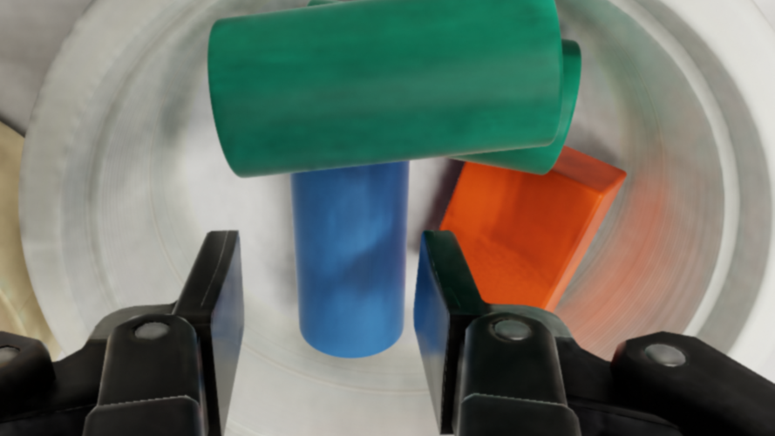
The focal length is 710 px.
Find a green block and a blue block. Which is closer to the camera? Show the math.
Green block: pixel (299, 81), depth ≈ 12.0 cm
Blue block: pixel (333, 240), depth ≈ 17.1 cm
Depths: 12.0 < 17.1
Answer: green block
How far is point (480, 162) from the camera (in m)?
0.159
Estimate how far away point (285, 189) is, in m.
0.200
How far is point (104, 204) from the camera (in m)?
0.150
